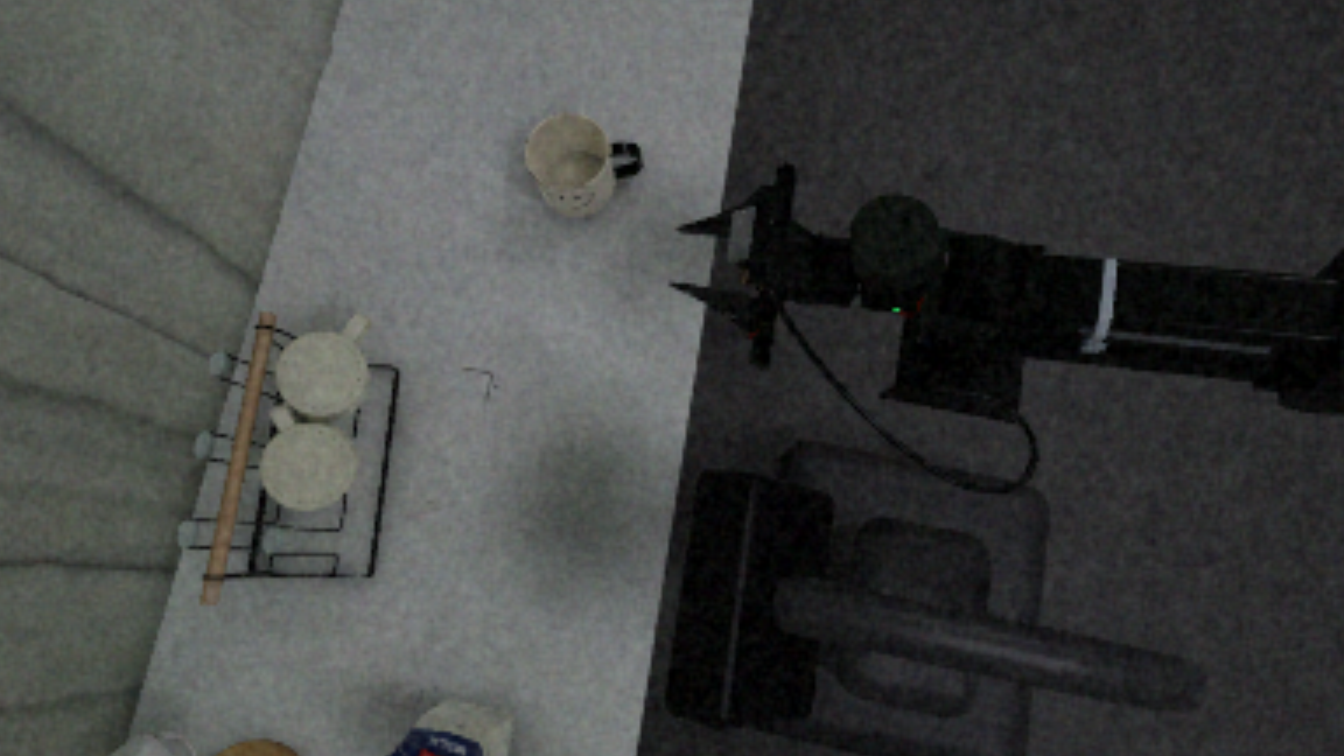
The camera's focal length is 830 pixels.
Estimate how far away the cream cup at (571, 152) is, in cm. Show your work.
True size ≈ 11.0 cm
Edges: (541, 122), (612, 193)
Size in the image = √((612 − 541)² + (193 − 122)²) = 100 px
Distance = focal length × true size / size in the image = 830 × 11.0 / 100 = 91.3 cm
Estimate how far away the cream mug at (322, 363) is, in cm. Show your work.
True size ≈ 8.3 cm
Edges: (322, 332), (322, 420)
Size in the image = 420 − 332 = 88 px
Distance = focal length × true size / size in the image = 830 × 8.3 / 88 = 78.3 cm
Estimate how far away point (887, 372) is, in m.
1.68
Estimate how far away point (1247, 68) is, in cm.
183.7
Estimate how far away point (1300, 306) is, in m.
0.56
